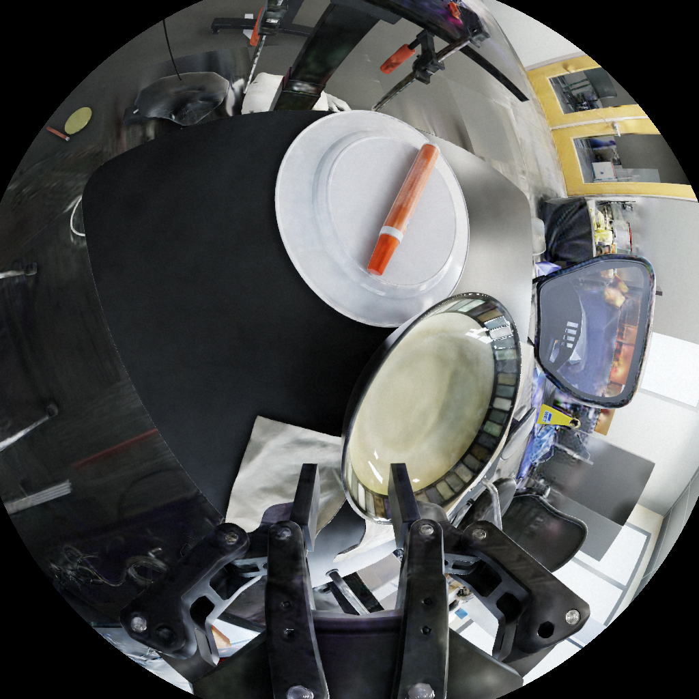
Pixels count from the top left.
Query: How far is the orange marker seen at (x=392, y=226) located from the surface at (x=295, y=409)? Answer in a sentence.
Result: They're about 14.6 centimetres apart.
Query: How far is the blue chair seen at (x=576, y=337) located from the bowl seen at (x=439, y=409)? Answer in a sentence.
Result: They're about 81.5 centimetres apart.
Query: How far is the surface at (x=462, y=296) located from the surface at (x=334, y=303)? Answer in a sentence.
Result: They're about 8.6 centimetres apart.
Query: How far is the surface at (x=320, y=448) located from the surface at (x=112, y=362)? Answer in a sentence.
Result: They're about 87.4 centimetres apart.
Query: How far is the surface at (x=403, y=307) located from the surface at (x=257, y=377)? Answer in a sentence.
Result: They're about 12.3 centimetres apart.
Query: Looking at this photo, what's the depth of the orange marker seen at (x=392, y=226)? Answer in a sentence.
Result: The orange marker seen at (x=392, y=226) sits about 16.0 centimetres away.
Query: So how far away from us is the bowl seen at (x=439, y=409) in this picture? Tell me briefly.
Result: Close to 24.8 centimetres.
